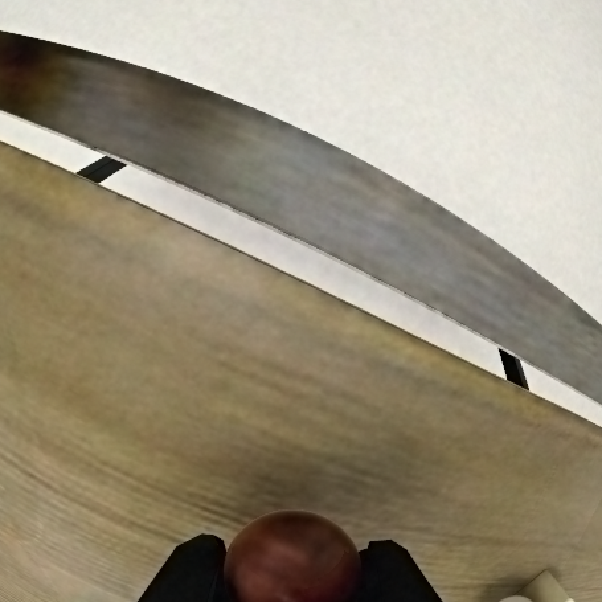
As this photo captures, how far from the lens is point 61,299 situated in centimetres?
10.5

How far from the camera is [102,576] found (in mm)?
121

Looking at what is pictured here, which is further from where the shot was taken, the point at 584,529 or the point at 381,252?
the point at 584,529

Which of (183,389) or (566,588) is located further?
(566,588)

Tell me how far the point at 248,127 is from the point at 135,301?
0.209 feet

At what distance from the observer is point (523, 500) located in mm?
134

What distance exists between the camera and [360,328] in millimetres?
115

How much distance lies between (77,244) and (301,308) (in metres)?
0.076

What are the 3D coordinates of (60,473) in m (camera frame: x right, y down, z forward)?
(-0.095, 0.067, 0.113)

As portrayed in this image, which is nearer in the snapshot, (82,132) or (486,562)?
(82,132)

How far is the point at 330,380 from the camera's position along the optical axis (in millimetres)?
116

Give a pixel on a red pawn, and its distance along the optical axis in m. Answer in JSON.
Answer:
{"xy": [298, 570], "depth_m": 0.058}

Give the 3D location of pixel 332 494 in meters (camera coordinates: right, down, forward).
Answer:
(0.012, 0.071, 0.123)

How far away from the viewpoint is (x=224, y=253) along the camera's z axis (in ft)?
0.355

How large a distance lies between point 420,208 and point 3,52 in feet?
0.566

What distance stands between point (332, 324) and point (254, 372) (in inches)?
1.13

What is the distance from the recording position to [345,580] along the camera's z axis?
0.197ft

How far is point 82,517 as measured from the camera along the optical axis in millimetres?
116
